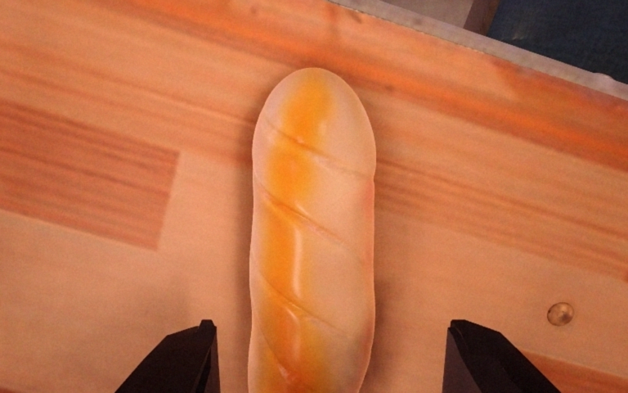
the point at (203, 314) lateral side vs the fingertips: left
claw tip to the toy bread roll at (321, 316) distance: 1.2 cm
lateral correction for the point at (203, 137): left
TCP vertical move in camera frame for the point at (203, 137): up
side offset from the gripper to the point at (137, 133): left: 5.1 cm
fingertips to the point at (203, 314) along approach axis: 3.5 cm
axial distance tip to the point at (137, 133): 3.4 cm
